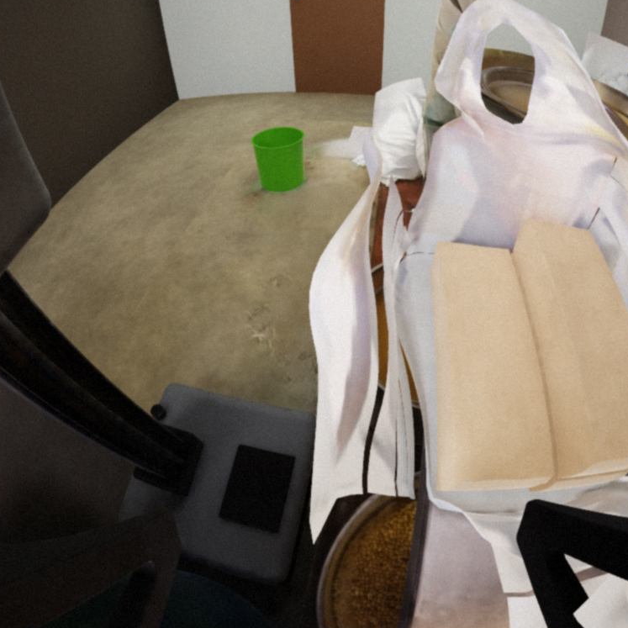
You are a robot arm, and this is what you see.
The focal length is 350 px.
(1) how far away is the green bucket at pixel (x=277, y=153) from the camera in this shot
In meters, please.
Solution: 1.626 meters
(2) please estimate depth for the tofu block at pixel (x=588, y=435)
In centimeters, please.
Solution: 15.4 centimeters
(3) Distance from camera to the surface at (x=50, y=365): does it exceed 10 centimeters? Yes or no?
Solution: yes
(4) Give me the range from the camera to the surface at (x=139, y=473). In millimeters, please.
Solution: 710 millimeters
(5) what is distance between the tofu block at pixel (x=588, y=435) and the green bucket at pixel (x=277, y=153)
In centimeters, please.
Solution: 175.5 centimeters
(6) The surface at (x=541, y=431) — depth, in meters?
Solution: 0.196 meters
